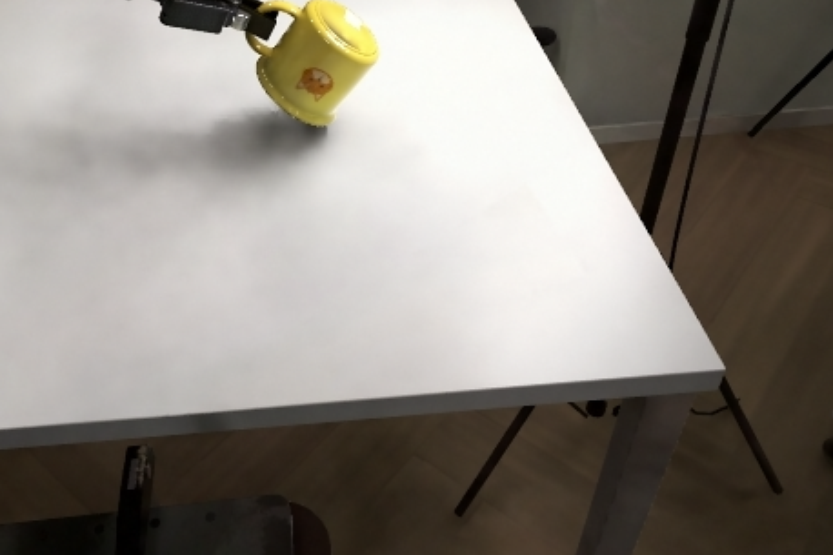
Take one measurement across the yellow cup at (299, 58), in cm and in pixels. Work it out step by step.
Physical span ~ 11.4 cm
Edges: (270, 98), (339, 4)
Apparent span = sqrt((339 - 270)**2 + (98 - 4)**2) = 117 px
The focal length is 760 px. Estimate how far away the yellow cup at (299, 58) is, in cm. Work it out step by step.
Distance = focal length * physical span / apparent span = 760 * 11.4 / 117 = 74.1 cm
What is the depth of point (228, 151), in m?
0.77
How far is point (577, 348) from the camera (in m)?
0.55
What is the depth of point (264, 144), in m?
0.77
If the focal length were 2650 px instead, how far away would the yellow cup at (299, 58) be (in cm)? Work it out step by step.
Distance = focal length * physical span / apparent span = 2650 * 11.4 / 117 = 258.2 cm
